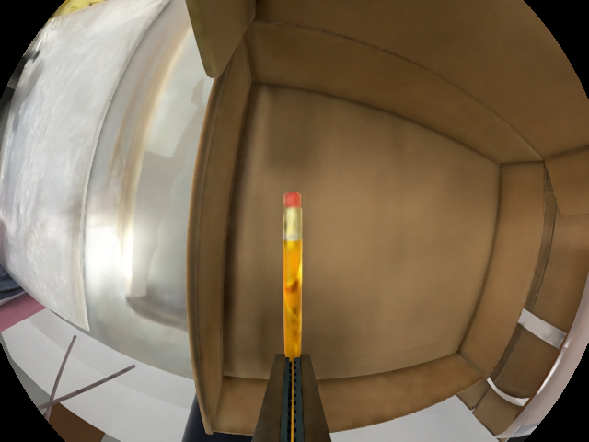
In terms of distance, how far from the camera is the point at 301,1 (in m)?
0.08

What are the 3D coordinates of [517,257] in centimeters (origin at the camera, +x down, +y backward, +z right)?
(4.9, -18.3, 30.1)

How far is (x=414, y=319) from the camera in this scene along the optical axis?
0.731ft

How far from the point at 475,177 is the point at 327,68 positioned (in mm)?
233

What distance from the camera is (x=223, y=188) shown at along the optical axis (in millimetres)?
146

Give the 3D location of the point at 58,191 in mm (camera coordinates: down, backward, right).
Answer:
(-35, -151, -283)

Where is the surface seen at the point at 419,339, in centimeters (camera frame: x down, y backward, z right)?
(15.7, -22.9, 16.5)

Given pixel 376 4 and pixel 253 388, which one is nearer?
pixel 376 4

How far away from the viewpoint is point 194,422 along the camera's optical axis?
0.20 meters

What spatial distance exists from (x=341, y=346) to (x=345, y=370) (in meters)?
0.04

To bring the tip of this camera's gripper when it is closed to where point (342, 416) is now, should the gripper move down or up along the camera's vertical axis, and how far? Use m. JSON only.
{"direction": "down", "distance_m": 0.123}

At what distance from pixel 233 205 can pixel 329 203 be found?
0.09 m

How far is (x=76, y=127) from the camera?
147 mm

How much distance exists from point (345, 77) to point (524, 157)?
26.0 centimetres

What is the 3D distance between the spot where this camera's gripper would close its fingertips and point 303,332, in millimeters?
122

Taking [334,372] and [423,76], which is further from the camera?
[334,372]

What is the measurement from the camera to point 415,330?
225mm

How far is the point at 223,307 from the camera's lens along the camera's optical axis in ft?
0.63

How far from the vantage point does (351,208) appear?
0.645 feet

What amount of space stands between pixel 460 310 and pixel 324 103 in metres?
0.33

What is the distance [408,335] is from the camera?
22.5cm

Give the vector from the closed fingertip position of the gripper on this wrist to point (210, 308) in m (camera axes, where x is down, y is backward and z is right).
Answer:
(-0.013, -0.050, -0.059)

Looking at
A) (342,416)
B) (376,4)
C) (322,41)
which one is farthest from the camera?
(342,416)

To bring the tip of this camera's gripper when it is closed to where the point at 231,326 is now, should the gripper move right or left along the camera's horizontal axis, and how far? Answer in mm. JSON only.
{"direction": "left", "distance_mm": 62}

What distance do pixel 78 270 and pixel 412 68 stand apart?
1.249 feet

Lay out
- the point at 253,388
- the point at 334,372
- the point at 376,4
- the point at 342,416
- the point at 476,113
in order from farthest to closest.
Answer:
the point at 334,372, the point at 253,388, the point at 342,416, the point at 476,113, the point at 376,4

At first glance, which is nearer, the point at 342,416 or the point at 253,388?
the point at 342,416
